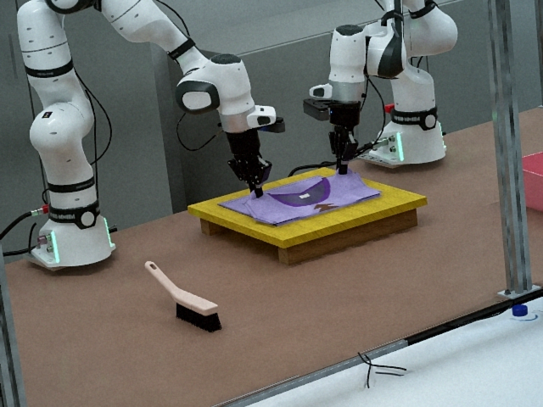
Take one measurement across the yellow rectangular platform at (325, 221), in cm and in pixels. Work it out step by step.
Real size ≈ 54.3 cm
Edge pixels: (203, 233), (416, 213)
Size in pixels = sqrt((416 - 203)^2 + (233 - 213)^2) = 214 px
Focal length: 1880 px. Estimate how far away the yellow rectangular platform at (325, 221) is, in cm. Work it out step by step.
Depth = focal length * real size / size in pixels = 1880 * 54.3 / 214 = 477.0 cm
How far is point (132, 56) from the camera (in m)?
6.038
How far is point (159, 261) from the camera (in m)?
4.566
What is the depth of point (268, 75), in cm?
632.9
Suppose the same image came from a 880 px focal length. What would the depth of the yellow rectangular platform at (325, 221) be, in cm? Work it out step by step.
Depth = focal length * real size / size in pixels = 880 * 54.3 / 214 = 223.3 cm
